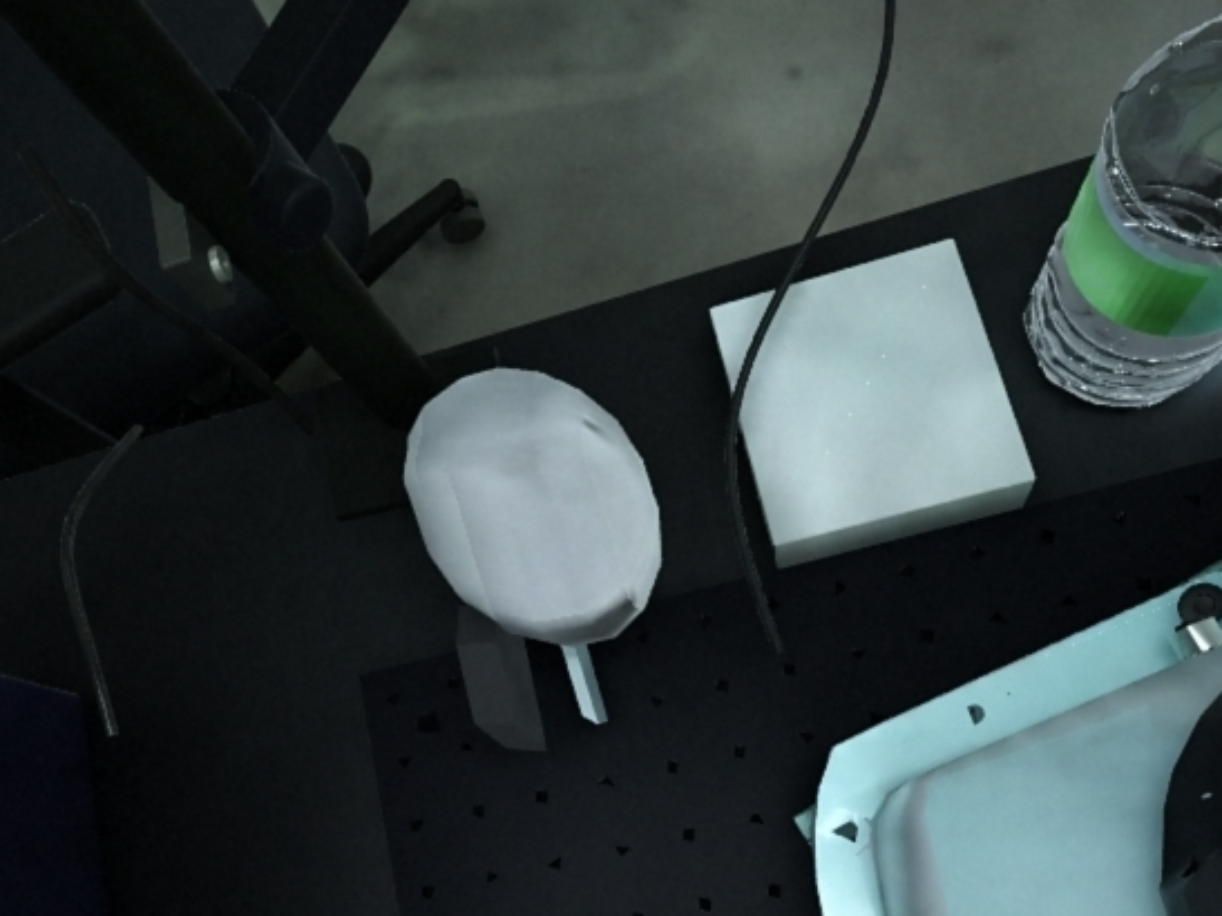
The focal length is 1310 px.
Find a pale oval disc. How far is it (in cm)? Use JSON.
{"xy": [539, 461], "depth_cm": 39.1}
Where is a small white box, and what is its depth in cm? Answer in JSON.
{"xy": [876, 454], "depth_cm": 47.2}
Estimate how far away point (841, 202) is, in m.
1.417
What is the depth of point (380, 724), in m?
0.522
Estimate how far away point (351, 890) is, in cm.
51.7
